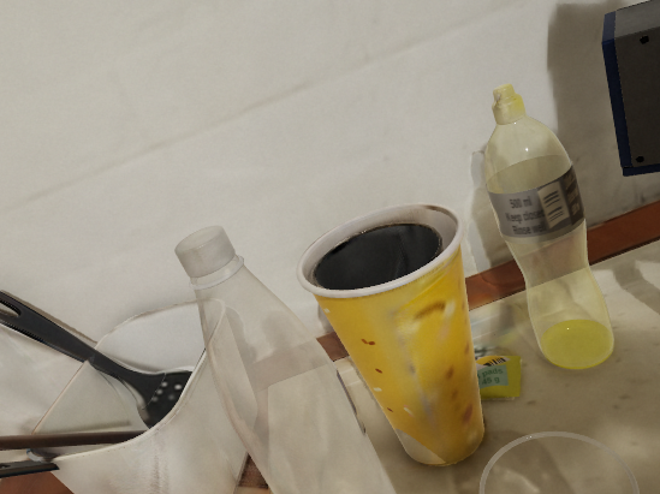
**Question:** what is distance of the yellow patterned tumbler at 404,331 to the camera
Give it in centimeters.
**Answer:** About 35.4 centimetres.

**Question:** What is the depth value of the spot at pixel 149,472 in centimeters?
**Answer:** About 39.1 centimetres.

**Question:** Which of these is closer to the viewer: the clear plastic bottle at 302,415 or the black slotted spatula at 156,394?
**Answer:** The clear plastic bottle.

**Question:** Length of the straight line joining the spot at pixel 189,327 and the yellow patterned tumbler at 404,331 in centimeters?
**Answer:** About 26.3 centimetres.

**Question:** From this vantage point, how far off is the spot at pixel 189,327 in centimeters?
**Answer:** About 54.2 centimetres.

**Question:** Determine the additional camera distance of the spot at pixel 137,343 over the spot at pixel 432,262. Give it in centimeters.
**Answer:** About 21.1 centimetres.

**Question:** Would you say the spot at pixel 451,365 sits under 26 centimetres away from the camera? True or false?
**Answer:** False.

**Question:** What's the distance from my viewpoint to the spot at pixel 76,478 in centimeters?
**Answer:** About 39.8 centimetres.

